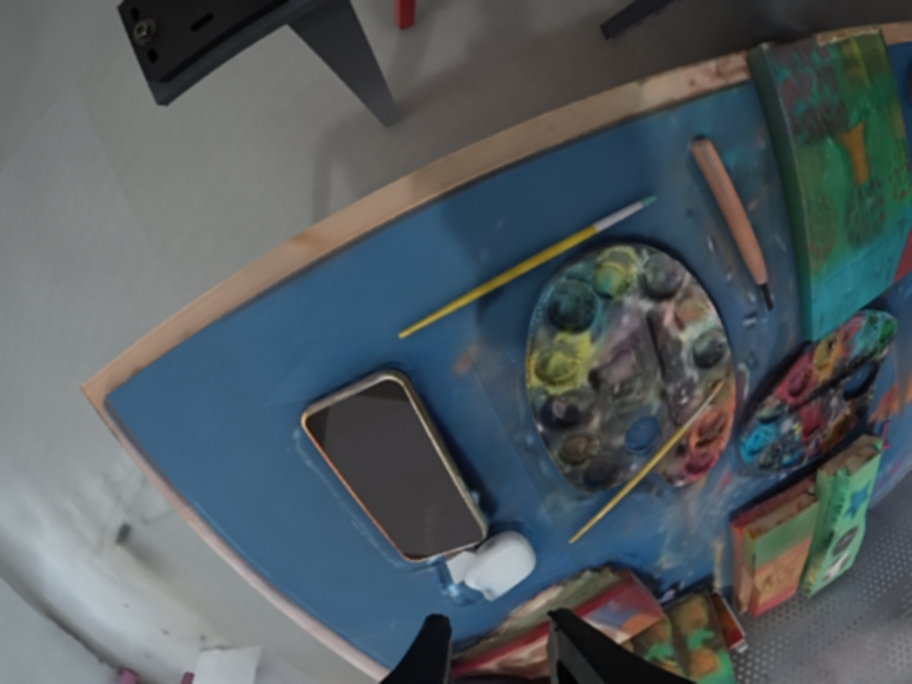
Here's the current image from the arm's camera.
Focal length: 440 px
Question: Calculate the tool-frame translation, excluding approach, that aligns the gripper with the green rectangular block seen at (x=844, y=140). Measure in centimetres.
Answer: right 26.1 cm, up 20.1 cm

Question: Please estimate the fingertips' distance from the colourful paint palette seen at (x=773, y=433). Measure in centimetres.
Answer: 33.0 cm

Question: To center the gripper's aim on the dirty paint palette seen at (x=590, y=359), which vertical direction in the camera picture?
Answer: up

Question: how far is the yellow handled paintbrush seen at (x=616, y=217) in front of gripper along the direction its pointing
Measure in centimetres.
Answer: 15.2 cm

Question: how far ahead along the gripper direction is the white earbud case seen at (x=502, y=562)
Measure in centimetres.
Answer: 20.5 cm

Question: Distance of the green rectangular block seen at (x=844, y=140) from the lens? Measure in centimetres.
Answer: 20.4 cm

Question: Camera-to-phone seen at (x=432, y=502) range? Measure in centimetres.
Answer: 29.1 cm

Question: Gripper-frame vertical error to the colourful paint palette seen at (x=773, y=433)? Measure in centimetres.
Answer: down 2.6 cm

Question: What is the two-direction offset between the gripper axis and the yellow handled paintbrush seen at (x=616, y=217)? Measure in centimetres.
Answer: right 8.0 cm, up 12.8 cm

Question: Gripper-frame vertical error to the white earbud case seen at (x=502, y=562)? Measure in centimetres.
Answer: down 11.6 cm

